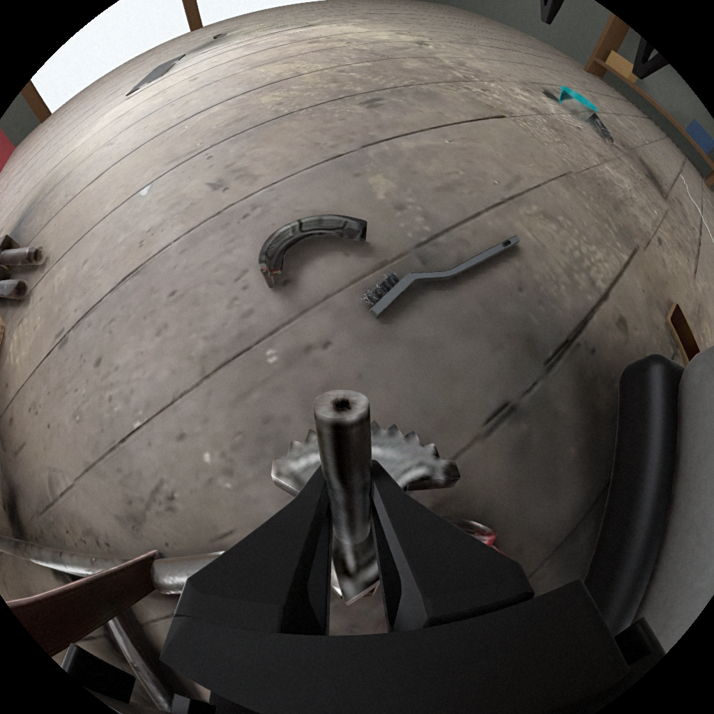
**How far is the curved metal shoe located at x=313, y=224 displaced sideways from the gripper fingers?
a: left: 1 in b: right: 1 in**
a

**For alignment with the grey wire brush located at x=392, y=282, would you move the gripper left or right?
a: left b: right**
b

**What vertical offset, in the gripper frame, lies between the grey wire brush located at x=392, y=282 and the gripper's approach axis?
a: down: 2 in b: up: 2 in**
b

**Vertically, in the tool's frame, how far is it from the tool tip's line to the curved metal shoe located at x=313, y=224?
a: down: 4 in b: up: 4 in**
b

